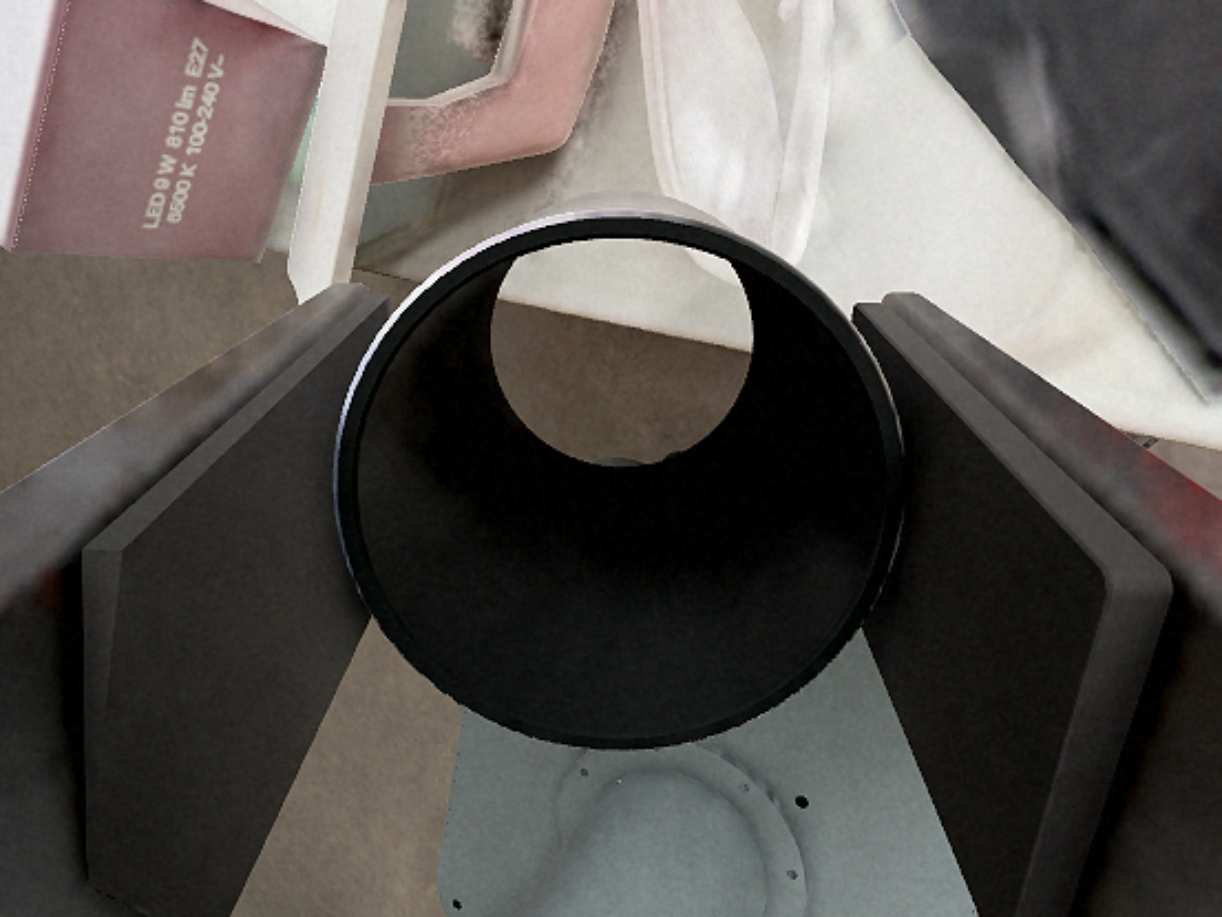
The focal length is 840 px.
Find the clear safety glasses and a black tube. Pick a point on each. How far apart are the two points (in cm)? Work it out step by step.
Clear safety glasses: at (688, 16), depth ≈ 22.2 cm
Black tube: at (772, 526), depth ≈ 9.7 cm
Difference in the image plane ≈ 12.0 cm
Depth difference = 22.2 - 9.7 = 12.5 cm
Straight-line distance = √(difference in the image plane² + depth difference²) = √(12.0² + 12.5²) = 17.3 cm
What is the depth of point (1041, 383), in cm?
6.2
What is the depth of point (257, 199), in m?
0.305
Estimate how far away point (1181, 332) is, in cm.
20.9
